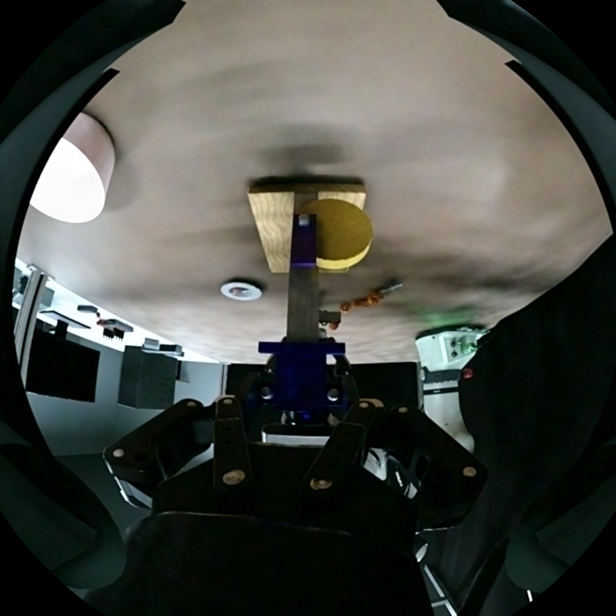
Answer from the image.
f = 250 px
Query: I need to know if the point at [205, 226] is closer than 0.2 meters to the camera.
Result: No
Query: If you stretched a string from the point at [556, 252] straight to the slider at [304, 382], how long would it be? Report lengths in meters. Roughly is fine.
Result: 0.46 meters
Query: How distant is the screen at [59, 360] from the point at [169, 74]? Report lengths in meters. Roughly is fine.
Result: 1.13 meters
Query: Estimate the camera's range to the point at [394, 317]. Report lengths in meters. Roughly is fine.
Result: 0.60 meters
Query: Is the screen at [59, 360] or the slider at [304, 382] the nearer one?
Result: The slider
